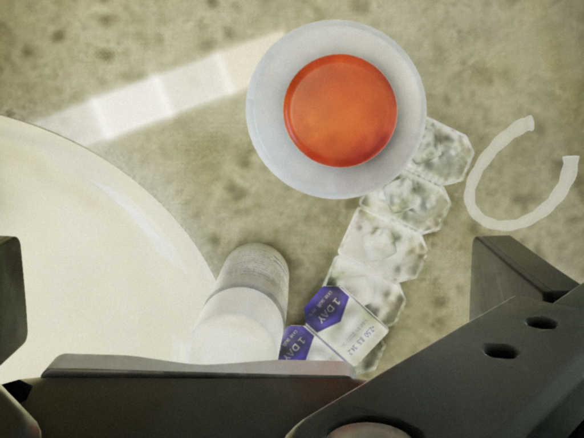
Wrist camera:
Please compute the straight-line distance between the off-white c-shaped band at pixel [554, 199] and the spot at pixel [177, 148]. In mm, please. 200
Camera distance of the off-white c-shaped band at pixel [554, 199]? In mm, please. 346
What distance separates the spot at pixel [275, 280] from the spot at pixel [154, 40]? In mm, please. 142
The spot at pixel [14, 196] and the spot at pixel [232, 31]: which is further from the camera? spot at pixel [14, 196]
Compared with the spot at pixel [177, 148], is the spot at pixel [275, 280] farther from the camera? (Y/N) N
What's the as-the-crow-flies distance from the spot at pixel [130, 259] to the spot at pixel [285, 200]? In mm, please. 196
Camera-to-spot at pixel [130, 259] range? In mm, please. 505
